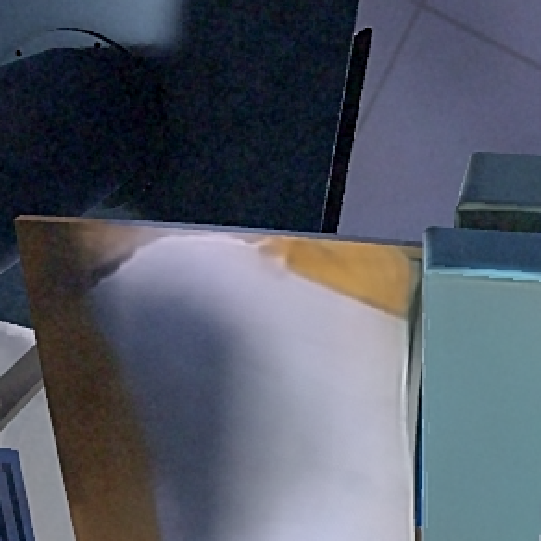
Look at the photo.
Operator: What depth would a depth sensor at the camera report for the spot at pixel (152, 143) in cm?
Robot: 89.6
Operator: Length of the straight line joining the spot at pixel (97, 17) and the spot at pixel (445, 490) in cm?
Robot: 70.8
Operator: how far away is the spot at pixel (119, 110) from the camera in this shot
[cm]
Robot: 84.2
Operator: How far is the spot at pixel (123, 104) beyond the spot at pixel (497, 469) as seen from the camera in cm?
Robot: 57.9
Operator: Depth ordering question: the spot at pixel (445, 490) in front of the spot at pixel (97, 17) relative to the camera? Answer yes or no.
Robot: yes
Operator: what is distance of the spot at pixel (175, 23) to the camera
[cm]
Robot: 85.1
Operator: Find the real distance, not the image one, between the spot at pixel (123, 104) and the spot at pixel (119, 110). [cm]
Robot: 1.1
Operator: Quick check: how far is the spot at pixel (152, 143) from the spot at pixel (497, 469) in cm?
Robot: 67.9
